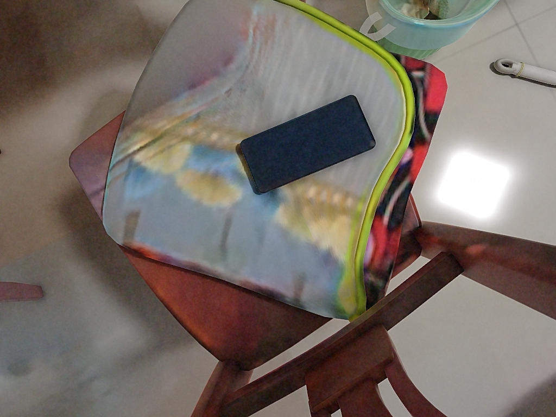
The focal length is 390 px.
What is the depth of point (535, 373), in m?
0.880
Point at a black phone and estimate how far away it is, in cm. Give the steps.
Position in the image: (299, 146)
Opposite edges: (249, 168), (366, 119)
Apparent size = √((366 − 249)² + (168 − 119)²) = 127 px
Real size ≈ 15.4 cm
Depth = focal length × real size / apparent size = 390 × 15.4 / 127 = 47.3 cm
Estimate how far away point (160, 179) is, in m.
0.511
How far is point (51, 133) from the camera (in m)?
1.020
